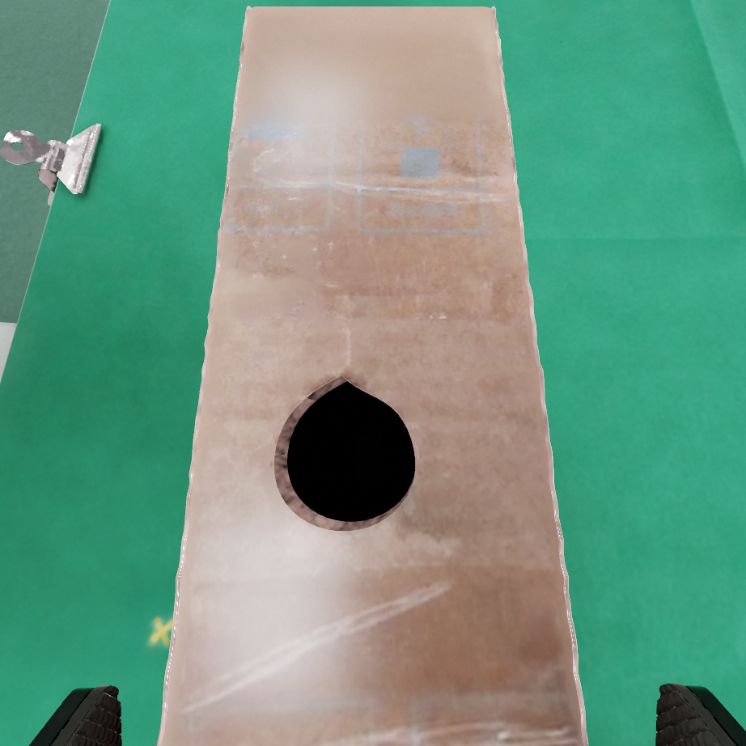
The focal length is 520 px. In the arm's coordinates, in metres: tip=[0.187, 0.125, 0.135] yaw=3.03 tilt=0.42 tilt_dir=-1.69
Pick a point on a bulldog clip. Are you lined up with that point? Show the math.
Bulldog clip: at (77, 157)
Spot straight below the gripper: (374, 580)
Offset right in the image ≈ -0.220 m
Offset up in the image ≈ 0.288 m
Image right, in the arm's axes = (cos(yaw), sin(yaw)) = (cos(3.03), sin(3.03)) = (-0.994, 0.111)
Image up, in the arm's axes = (-sin(yaw), cos(yaw)) = (-0.111, -0.994)
Move = offset right × image right + offset up × image up = -0.220 × (-0.994, 0.111) + 0.288 × (-0.111, -0.994) = (0.187, -0.311) m
New position = tip + move = (0.187, 0.125) + (0.187, -0.311) = (0.374, -0.186) m
Distance to move = √(0.187² + (-0.311)²) = 0.363 m
Lined up (within 0.02 m)? 0.363 ≥ 0.02, so no
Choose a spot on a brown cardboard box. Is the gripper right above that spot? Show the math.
Brown cardboard box: at (349, 409)
Spot straight below the gripper: (374, 580)
Offset right in the image ≈ -0.007 m
Offset up in the image ≈ 0.052 m
Image right, in the arm's axes = (cos(yaw), sin(yaw)) = (cos(3.03), sin(3.03)) = (-0.994, 0.111)
Image up, in the arm's axes = (-sin(yaw), cos(yaw)) = (-0.111, -0.994)
Move = offset right × image right + offset up × image up = -0.007 × (-0.994, 0.111) + 0.052 × (-0.111, -0.994) = (0.001, -0.052) m
New position = tip + move = (0.187, 0.125) + (0.001, -0.052) = (0.188, 0.073) m
Distance to move = √(0.001² + (-0.052)²) = 0.052 m
Lined up (within 0.02 m)? 0.052 ≥ 0.02, so no
